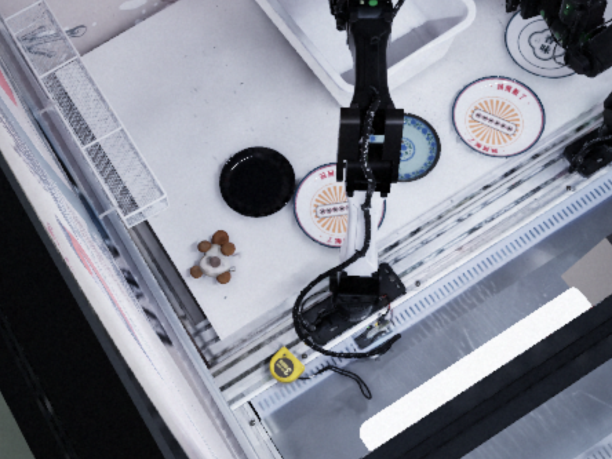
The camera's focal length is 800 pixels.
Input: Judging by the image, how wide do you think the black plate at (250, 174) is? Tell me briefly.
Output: Roughly 15cm.
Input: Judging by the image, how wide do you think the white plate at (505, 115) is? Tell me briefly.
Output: Roughly 18cm.
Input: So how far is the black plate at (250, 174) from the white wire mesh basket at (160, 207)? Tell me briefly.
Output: Somewhere around 39cm.
